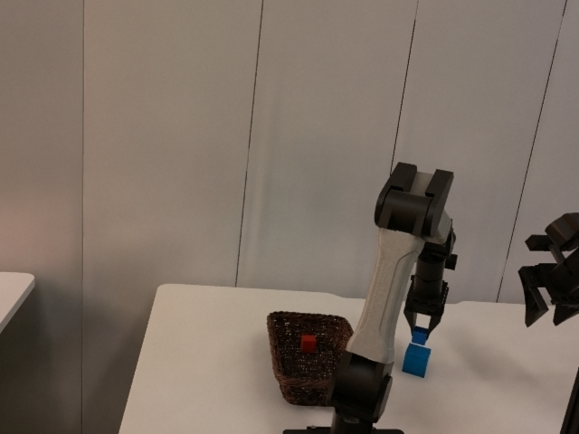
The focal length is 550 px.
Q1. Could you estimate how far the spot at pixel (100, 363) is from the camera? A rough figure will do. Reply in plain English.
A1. I'd estimate 5 feet.

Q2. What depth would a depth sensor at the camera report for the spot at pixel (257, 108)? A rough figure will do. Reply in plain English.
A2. 5 feet, roughly.

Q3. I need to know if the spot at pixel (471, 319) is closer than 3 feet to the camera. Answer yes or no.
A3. No.

